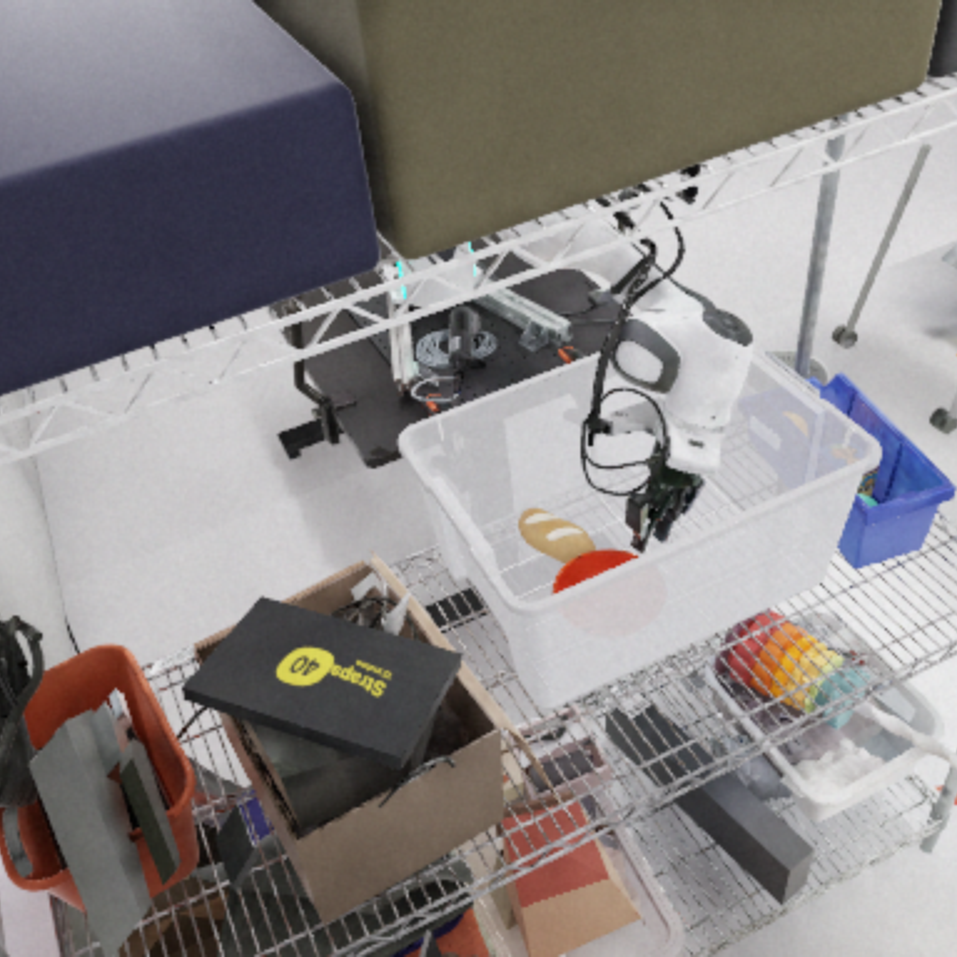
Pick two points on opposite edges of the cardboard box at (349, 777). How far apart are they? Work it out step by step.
Physical size ≈ 28.8 cm
Edges: (269, 819), (495, 702)
Size in the image = √((495 - 269)² + (819 - 702)²) = 254 px
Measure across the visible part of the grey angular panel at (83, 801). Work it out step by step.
Physical size ≈ 21.0 cm
Edges: (57, 729), (131, 932)
Size in the image = √((131 - 57)² + (932 - 729)²) = 216 px
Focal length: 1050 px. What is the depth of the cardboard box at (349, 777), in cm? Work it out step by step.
Distance from the camera = focal length × physical size / size in the image = 1050 × 28.8 / 254 = 119.1 cm
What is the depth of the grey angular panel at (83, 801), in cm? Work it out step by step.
Distance from the camera = focal length × physical size / size in the image = 1050 × 21.0 / 216 = 102.1 cm
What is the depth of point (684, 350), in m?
1.311
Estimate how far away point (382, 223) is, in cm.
71.7
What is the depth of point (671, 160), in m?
0.750
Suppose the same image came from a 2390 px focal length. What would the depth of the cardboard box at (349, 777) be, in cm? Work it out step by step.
Distance from the camera = focal length × physical size / size in the image = 2390 × 28.8 / 254 = 271.0 cm
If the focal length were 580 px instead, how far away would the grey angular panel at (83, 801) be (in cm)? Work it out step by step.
Distance from the camera = focal length × physical size / size in the image = 580 × 21.0 / 216 = 56.4 cm
